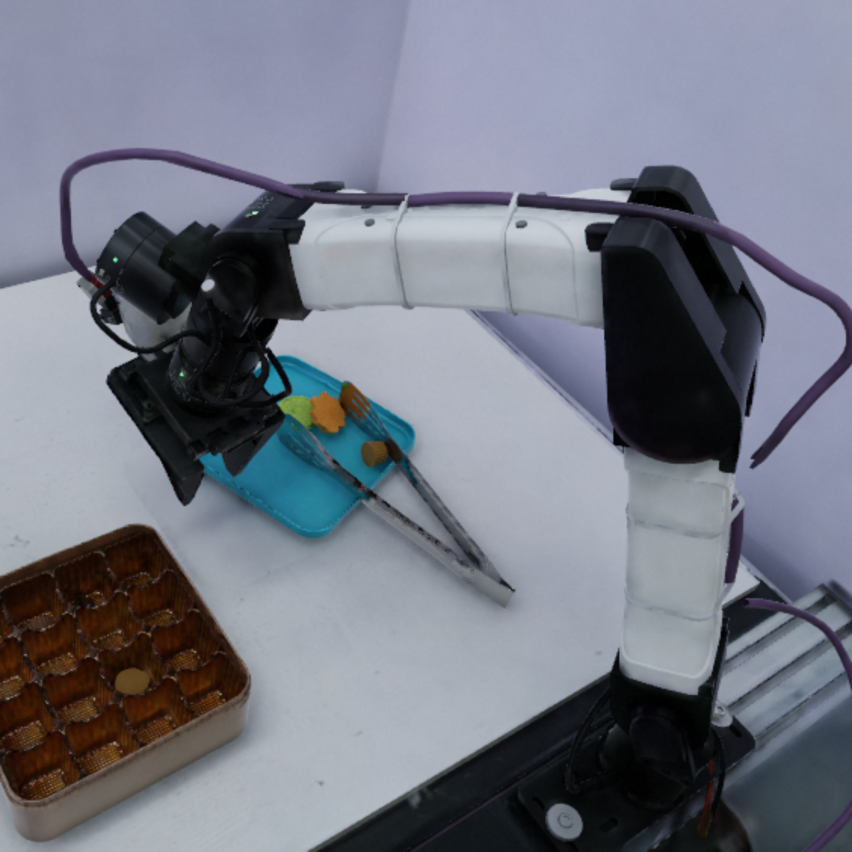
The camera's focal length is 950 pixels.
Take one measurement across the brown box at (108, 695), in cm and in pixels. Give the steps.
Actual size ~ 19.8 cm
Edge pixels: (47, 556), (148, 786)
Apparent size = sqrt((148 - 47)**2 + (786 - 556)**2) = 251 px
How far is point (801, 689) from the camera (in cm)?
81.5
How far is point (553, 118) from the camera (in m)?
1.009
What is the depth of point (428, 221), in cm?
50.7
